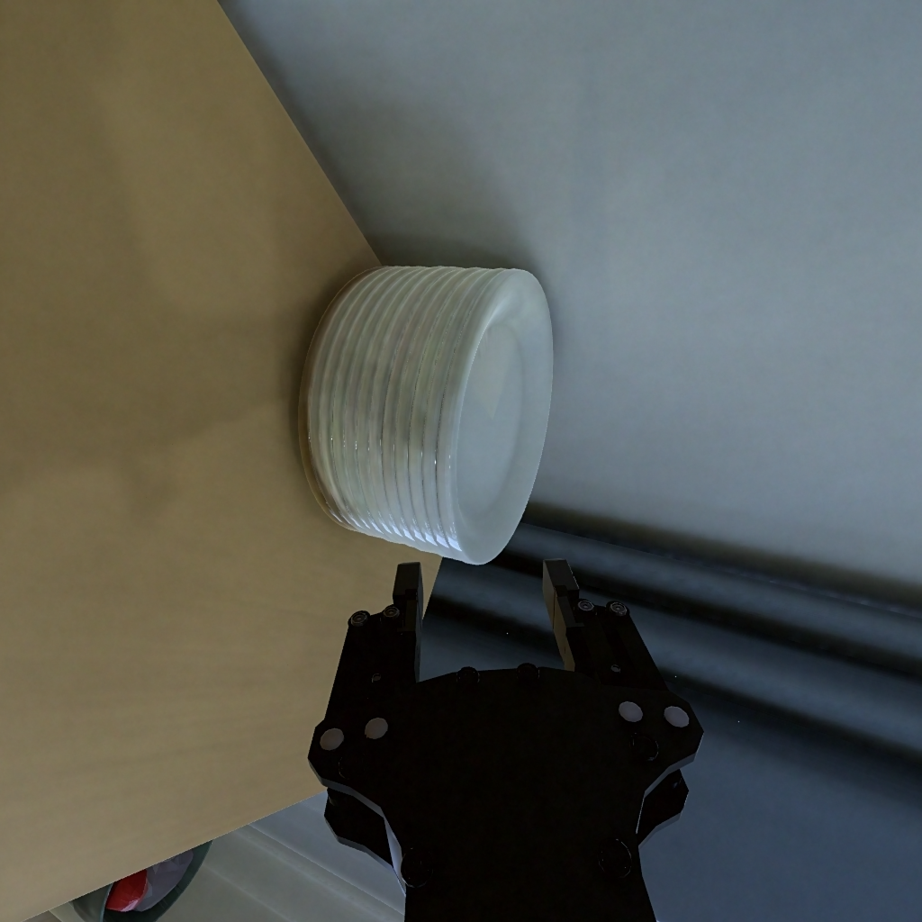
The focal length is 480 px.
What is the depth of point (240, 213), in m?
0.244
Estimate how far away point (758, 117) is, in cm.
20.9
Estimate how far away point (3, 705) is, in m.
0.188
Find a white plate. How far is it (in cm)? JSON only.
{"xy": [493, 434], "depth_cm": 34.7}
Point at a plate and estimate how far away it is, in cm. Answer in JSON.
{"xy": [318, 335], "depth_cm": 28.2}
